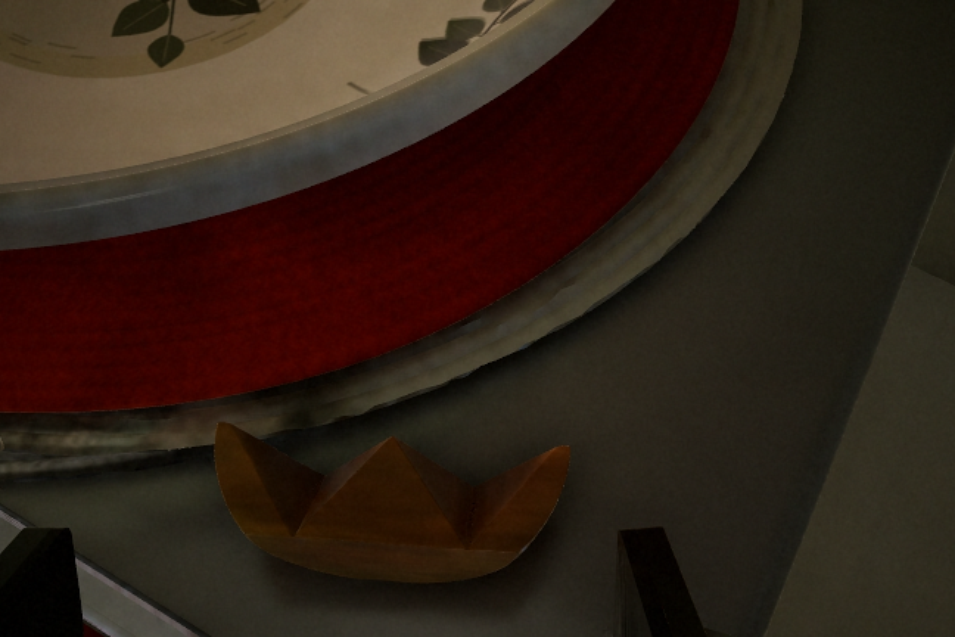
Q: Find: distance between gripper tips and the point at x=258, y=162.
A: 2.7 inches
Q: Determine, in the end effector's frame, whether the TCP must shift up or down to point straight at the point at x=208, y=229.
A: up
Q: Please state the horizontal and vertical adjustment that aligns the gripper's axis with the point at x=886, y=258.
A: right: 5.2 inches; up: 1.1 inches
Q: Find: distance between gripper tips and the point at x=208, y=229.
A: 4.4 inches
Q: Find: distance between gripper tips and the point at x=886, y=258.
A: 6.6 inches
